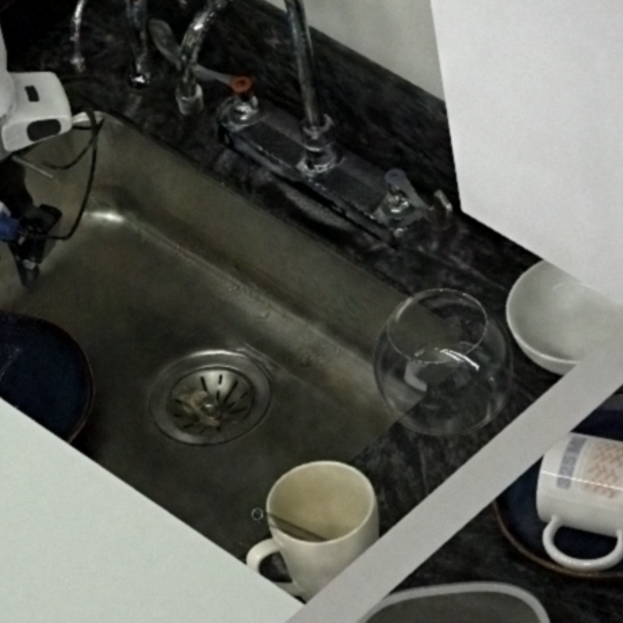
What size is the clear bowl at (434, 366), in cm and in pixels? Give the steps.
Physical span ~ 13.3 cm
Edge pixels: (442, 288), (442, 437)
Span in pixels = 437 - 288 = 149 px
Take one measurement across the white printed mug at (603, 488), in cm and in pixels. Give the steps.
Physical span ~ 11.4 cm
Edge pixels: (588, 571), (613, 440)
Span in pixels = sqrt((613 - 588)**2 + (571 - 440)**2) = 133 px
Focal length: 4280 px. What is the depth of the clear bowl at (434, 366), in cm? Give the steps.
Depth = focal length * physical span / span in pixels = 4280 * 13.3 / 149 = 382.0 cm
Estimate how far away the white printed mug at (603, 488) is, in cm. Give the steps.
Depth = focal length * physical span / span in pixels = 4280 * 11.4 / 133 = 366.9 cm
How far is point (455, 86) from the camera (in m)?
3.225
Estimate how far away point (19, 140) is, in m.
3.827
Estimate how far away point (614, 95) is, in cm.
306.6
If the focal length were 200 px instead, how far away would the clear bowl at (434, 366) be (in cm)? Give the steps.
Depth = focal length * physical span / span in pixels = 200 * 13.3 / 149 = 17.9 cm
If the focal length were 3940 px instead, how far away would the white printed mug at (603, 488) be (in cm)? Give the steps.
Depth = focal length * physical span / span in pixels = 3940 * 11.4 / 133 = 337.7 cm
